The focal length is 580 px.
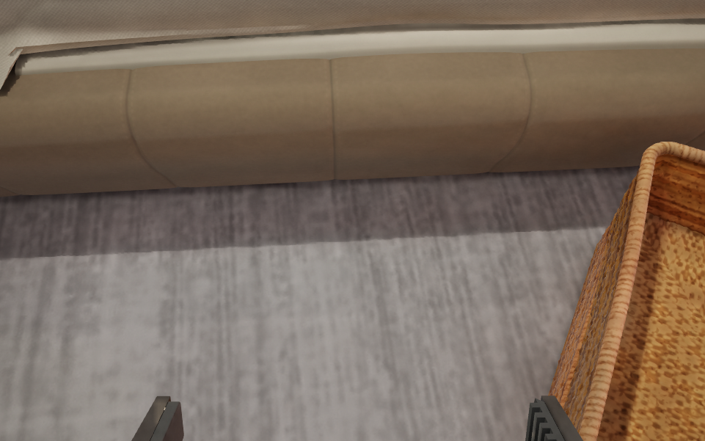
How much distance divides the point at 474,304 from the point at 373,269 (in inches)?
5.72

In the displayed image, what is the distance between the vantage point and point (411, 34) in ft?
2.201

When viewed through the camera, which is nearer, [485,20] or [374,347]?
[485,20]

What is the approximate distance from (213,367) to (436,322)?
299 millimetres

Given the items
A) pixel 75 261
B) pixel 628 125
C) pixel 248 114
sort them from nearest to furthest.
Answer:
pixel 248 114 < pixel 628 125 < pixel 75 261

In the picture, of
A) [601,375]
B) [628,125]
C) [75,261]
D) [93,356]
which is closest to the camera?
[601,375]

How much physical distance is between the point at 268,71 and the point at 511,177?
425mm

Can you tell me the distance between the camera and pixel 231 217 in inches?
33.43

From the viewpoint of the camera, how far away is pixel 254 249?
32.48 inches

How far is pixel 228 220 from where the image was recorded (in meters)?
0.847

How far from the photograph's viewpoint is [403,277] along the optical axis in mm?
806

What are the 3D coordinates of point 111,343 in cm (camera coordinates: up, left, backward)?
(-16.3, 31.8, -75.8)

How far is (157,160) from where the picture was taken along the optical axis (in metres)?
0.687

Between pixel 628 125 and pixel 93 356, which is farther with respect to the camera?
pixel 93 356

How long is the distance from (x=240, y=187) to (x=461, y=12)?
411 mm

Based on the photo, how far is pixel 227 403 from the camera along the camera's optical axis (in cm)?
72.3

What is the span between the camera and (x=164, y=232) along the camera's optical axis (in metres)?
0.836

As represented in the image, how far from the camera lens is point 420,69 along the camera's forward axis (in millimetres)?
655

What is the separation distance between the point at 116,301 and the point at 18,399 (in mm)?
163

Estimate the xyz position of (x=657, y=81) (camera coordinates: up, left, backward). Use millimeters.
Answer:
(157, -345, -655)

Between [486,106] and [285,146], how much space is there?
0.234 m

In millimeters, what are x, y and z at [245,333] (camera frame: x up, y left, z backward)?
(-150, 143, -766)

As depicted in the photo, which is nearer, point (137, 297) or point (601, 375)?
point (601, 375)
